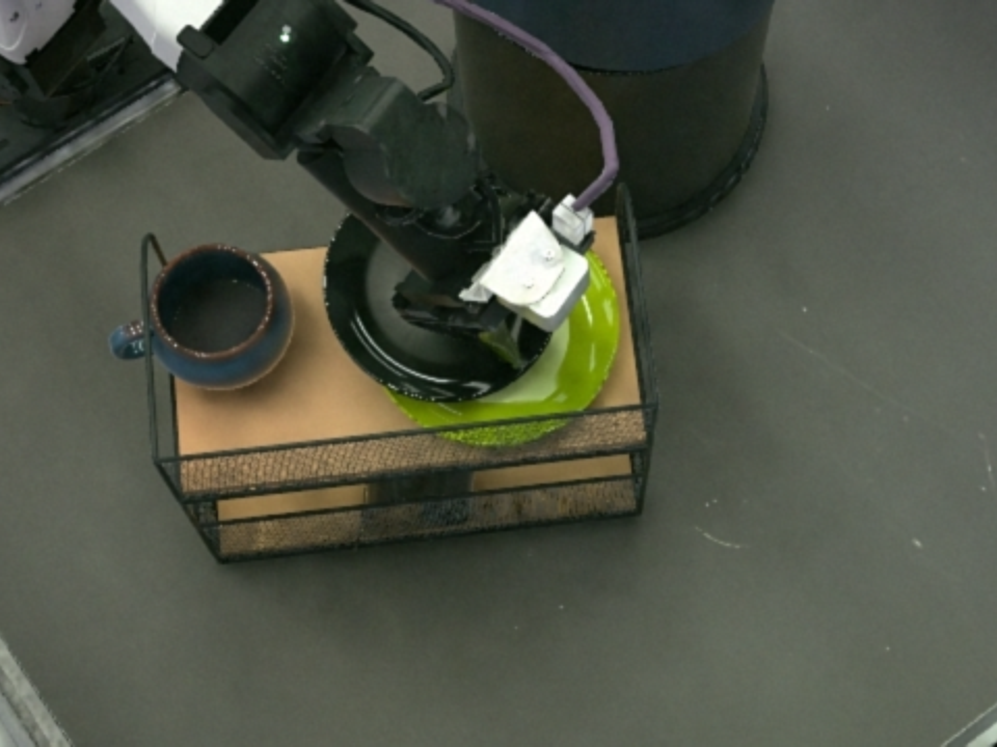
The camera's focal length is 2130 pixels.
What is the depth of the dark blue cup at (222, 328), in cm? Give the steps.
Real span ≈ 8.9 cm
Edge pixels: (217, 242), (226, 389)
Span in pixels = √((226 - 217)² + (389 - 242)²) = 147 px
Depth = focal length × real span / span in pixels = 2130 × 8.9 / 147 = 129.0 cm
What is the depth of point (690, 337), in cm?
153.0
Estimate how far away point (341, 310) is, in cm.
131.5
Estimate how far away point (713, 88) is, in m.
1.376
